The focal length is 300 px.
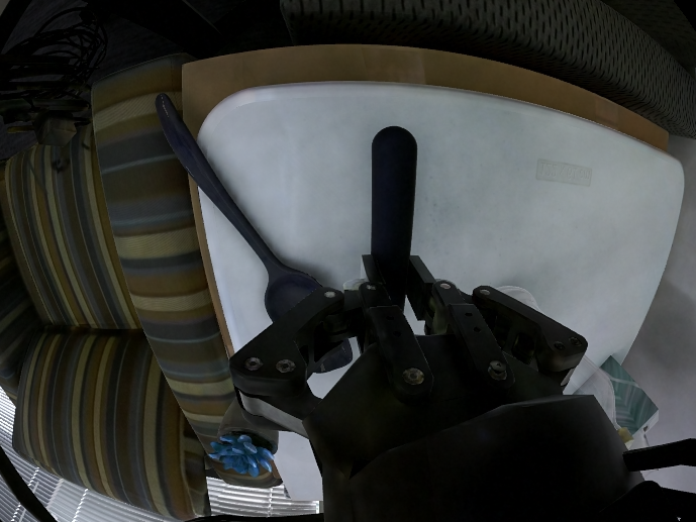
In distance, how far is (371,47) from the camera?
18.8 centimetres

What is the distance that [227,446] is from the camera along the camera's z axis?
8.55 inches

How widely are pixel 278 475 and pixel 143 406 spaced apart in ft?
0.893

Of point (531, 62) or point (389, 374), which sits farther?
point (531, 62)

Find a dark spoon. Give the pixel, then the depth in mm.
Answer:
[197,166], 174 mm

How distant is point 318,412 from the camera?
6.9 centimetres

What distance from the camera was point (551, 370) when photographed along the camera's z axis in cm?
8.7

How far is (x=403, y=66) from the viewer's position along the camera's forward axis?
195 mm

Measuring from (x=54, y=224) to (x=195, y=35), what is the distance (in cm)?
51.6

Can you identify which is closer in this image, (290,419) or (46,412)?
(290,419)

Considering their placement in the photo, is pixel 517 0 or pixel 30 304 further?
pixel 30 304

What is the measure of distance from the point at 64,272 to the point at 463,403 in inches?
29.71

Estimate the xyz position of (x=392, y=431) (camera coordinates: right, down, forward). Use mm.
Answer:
(11, 41, 64)

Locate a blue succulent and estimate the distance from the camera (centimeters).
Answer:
[233, 429], 22.4 centimeters

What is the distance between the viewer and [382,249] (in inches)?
6.17

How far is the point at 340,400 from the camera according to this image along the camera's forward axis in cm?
7.3

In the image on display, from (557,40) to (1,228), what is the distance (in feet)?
3.634

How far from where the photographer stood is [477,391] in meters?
0.074

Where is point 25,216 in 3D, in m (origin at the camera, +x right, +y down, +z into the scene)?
(-0.736, -0.107, 0.383)
